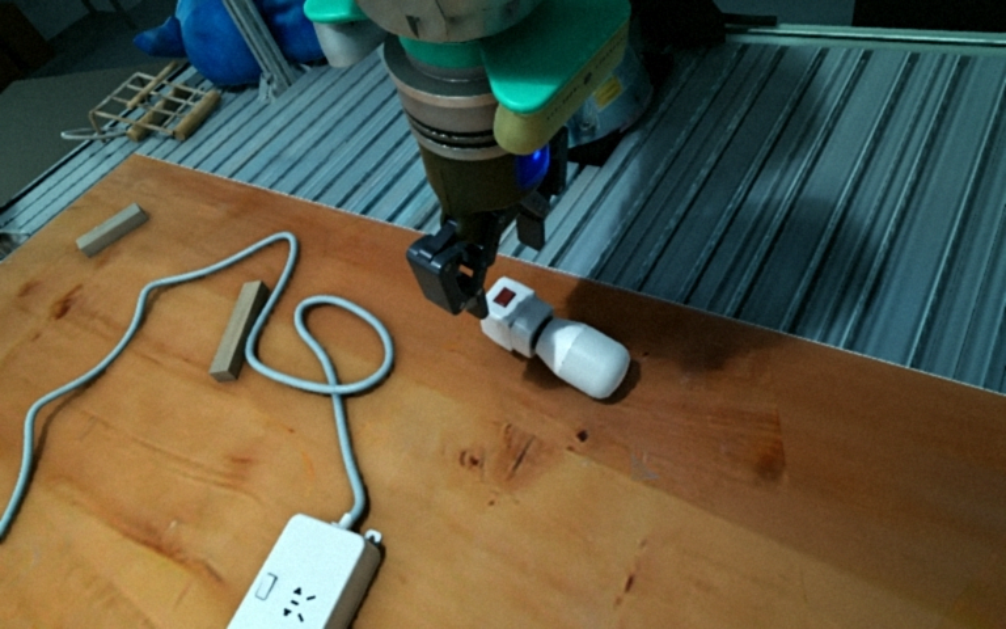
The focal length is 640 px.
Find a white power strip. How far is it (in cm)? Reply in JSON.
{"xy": [320, 587], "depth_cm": 45.3}
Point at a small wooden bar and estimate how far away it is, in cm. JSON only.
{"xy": [242, 311], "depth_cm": 68.5}
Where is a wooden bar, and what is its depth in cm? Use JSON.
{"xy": [100, 239], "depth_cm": 86.9}
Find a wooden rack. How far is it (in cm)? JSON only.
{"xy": [193, 115], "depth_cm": 103.1}
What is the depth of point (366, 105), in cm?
93.8
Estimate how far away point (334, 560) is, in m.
0.46
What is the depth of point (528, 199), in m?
0.42
